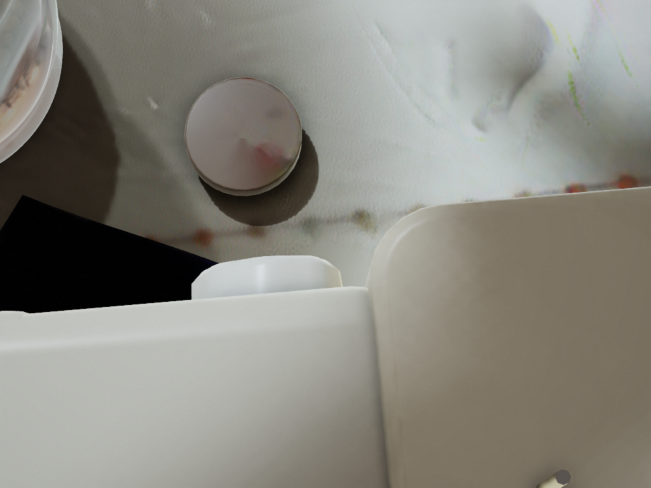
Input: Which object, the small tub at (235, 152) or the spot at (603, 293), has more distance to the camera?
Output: Probably the small tub at (235, 152).
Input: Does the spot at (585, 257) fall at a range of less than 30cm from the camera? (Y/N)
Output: N.
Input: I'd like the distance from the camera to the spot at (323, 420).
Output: Close to 62.4cm.
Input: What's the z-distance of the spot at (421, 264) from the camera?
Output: It's roughly 62.9cm from the lens.
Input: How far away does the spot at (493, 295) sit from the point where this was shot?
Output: Close to 62.8cm.
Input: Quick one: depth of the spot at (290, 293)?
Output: It's roughly 63.7cm from the lens.
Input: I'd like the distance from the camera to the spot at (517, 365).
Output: It's about 62.5cm away.
